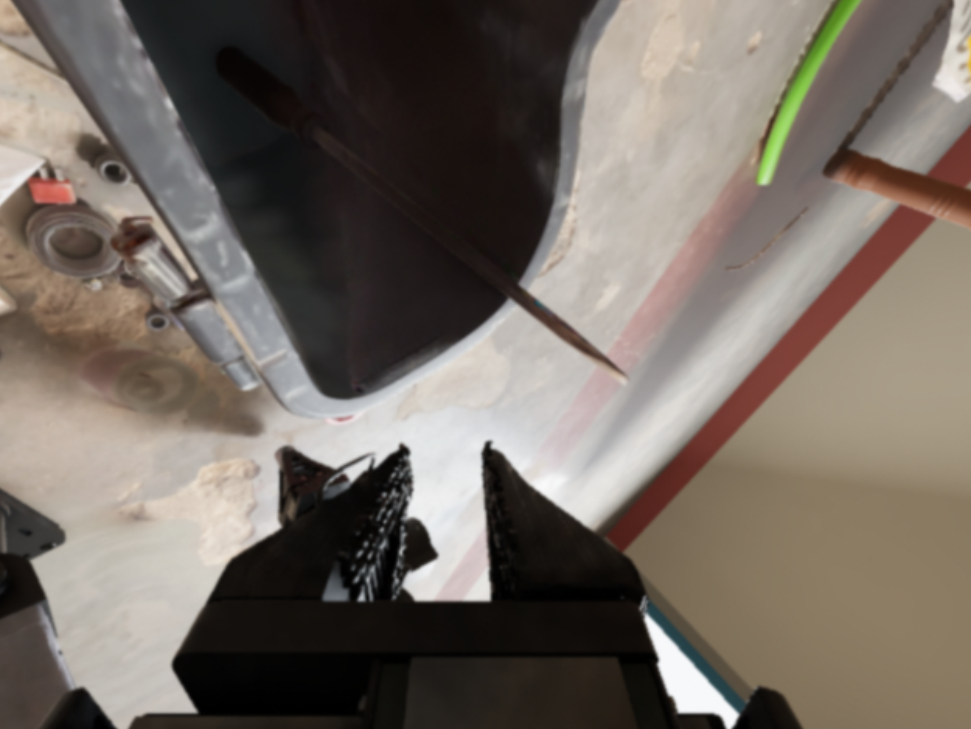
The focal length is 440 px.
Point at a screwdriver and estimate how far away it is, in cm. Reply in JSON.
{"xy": [272, 94], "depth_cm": 30.1}
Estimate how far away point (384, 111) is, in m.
0.313
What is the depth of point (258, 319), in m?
0.170
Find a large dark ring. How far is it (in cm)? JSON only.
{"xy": [80, 213], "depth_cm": 33.1}
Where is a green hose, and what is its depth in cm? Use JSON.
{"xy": [797, 83], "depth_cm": 82.5}
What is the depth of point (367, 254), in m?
0.308
